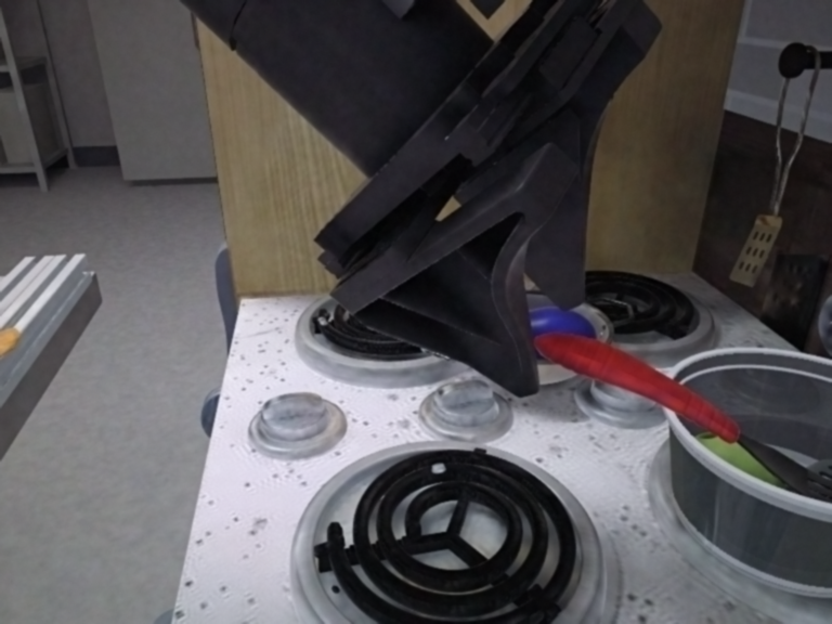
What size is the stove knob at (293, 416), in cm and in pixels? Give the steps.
Actual size ≈ 3.5 cm
Edge pixels: (261, 416), (326, 416)
Size in the image = 326 - 261 = 65 px
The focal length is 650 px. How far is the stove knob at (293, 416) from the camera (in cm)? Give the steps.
Distance from the camera = focal length · actual size / size in the image = 650 · 3.5 / 65 = 35.0 cm
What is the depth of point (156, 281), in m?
2.038
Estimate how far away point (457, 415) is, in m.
0.357
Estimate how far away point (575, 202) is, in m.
0.236
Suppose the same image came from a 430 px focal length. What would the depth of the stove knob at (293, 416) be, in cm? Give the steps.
Distance from the camera = focal length · actual size / size in the image = 430 · 3.5 / 65 = 23.2 cm
